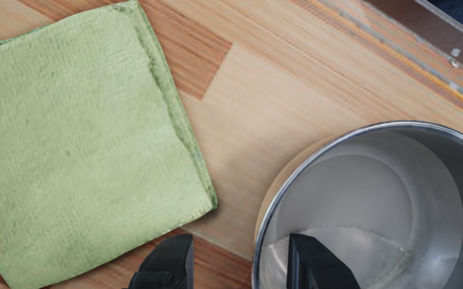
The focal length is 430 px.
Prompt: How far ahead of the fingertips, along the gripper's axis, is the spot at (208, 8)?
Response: 1.5 inches from the fingertips.

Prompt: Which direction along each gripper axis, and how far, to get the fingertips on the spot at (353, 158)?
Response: Measured from the fingertips in the gripper's own frame, the spot at (353, 158) lies 2.3 inches right, 1.3 inches up and 1.9 inches forward.

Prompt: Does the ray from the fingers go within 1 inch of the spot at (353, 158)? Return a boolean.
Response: false

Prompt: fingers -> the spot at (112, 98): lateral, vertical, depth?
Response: About 2.2 inches left, 2.6 inches up and 1.0 inches forward.

